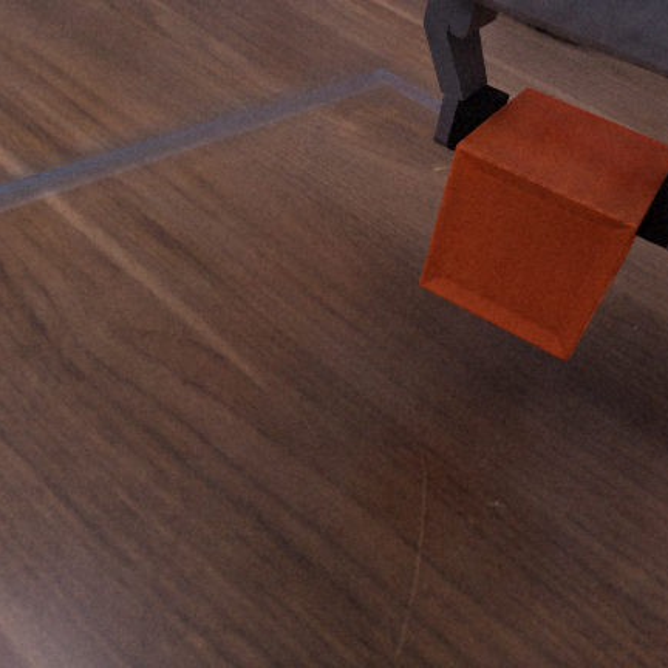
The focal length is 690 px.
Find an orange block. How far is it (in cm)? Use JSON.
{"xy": [509, 211], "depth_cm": 19.6}
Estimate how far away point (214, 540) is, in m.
0.21
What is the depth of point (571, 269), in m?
0.20
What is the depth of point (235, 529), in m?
0.21
